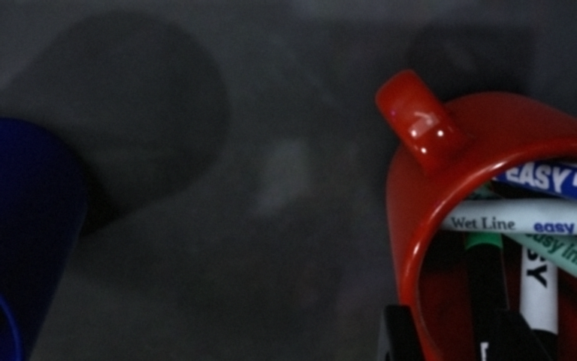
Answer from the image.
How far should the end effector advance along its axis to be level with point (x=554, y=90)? About 12 centimeters.
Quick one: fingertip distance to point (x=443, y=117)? About 7 centimeters.
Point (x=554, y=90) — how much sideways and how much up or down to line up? Right by 6 centimeters, up by 5 centimeters.
